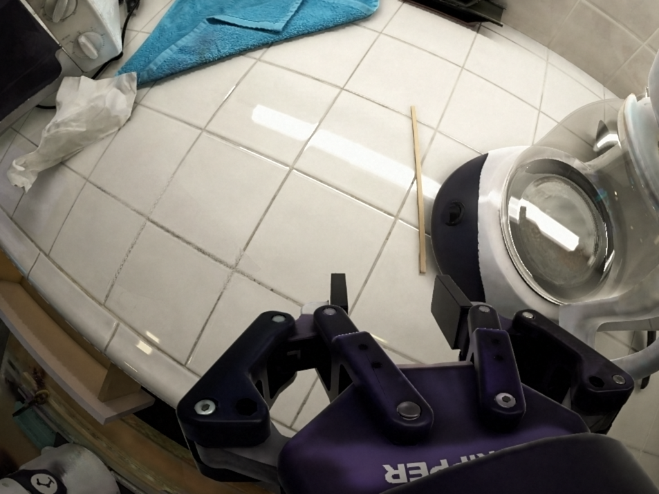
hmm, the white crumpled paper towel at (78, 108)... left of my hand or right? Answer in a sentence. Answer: In the photo, the white crumpled paper towel at (78, 108) is found to the left of the gripper.
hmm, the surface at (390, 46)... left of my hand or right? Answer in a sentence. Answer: In the photo, the surface at (390, 46) is found to the right of the gripper.
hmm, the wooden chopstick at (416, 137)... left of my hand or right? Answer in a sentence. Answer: In the photo, the wooden chopstick at (416, 137) is found to the right of the gripper.
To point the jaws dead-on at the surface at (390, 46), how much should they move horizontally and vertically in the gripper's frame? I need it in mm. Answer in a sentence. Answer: The alignment correction needed for the surface at (390, 46) in the gripper's own frame is 46mm right and 195mm up.
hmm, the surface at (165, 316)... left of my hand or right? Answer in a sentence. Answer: In the photo, the surface at (165, 316) is found to the left of the gripper.
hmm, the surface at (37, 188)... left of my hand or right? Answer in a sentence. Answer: In the photo, the surface at (37, 188) is found to the left of the gripper.
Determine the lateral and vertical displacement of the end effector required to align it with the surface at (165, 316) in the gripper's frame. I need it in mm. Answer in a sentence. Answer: To center the surface at (165, 316) on the tool axis, the gripper moves 185mm left and 78mm down.
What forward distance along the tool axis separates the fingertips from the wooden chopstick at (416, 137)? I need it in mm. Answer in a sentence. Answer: Depth-wise, along the approach, the wooden chopstick at (416, 137) lies in front of the fingers by 188mm.
